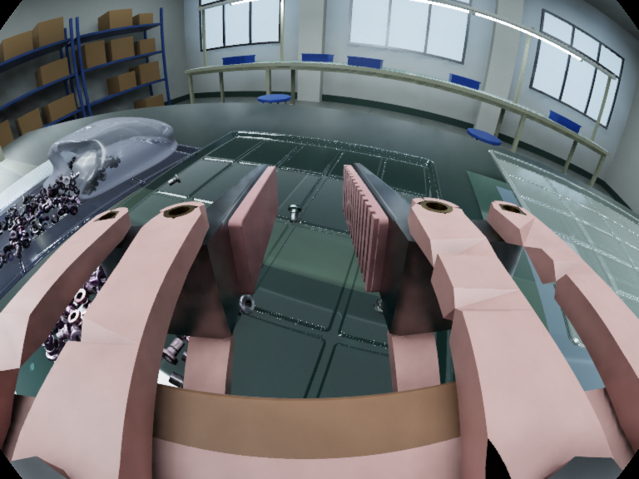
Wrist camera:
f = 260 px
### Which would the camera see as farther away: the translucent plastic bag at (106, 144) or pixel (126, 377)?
It would be the translucent plastic bag at (106, 144).

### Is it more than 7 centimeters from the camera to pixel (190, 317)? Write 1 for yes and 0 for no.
0

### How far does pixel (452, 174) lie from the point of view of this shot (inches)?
About 10.1 inches.

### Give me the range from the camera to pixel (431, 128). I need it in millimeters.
It's roughly 399 millimeters from the lens.

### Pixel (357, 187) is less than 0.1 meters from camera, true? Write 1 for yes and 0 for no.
1

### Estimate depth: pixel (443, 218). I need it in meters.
Around 0.038 meters.

